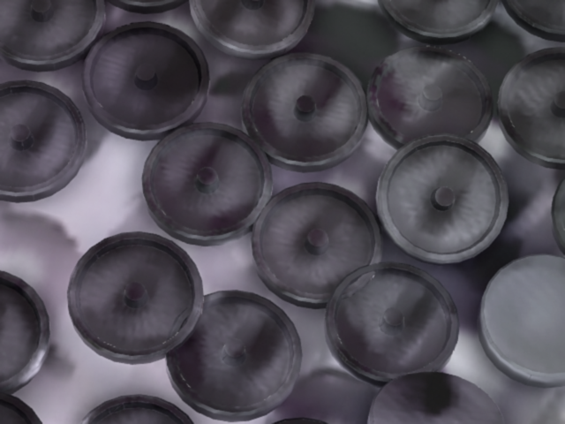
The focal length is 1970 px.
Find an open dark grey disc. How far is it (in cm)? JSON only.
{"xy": [462, 181], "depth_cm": 52.0}
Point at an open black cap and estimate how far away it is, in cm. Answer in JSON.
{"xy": [139, 96], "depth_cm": 53.3}
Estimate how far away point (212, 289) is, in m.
0.514
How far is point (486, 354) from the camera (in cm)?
50.7
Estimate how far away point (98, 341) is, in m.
0.495
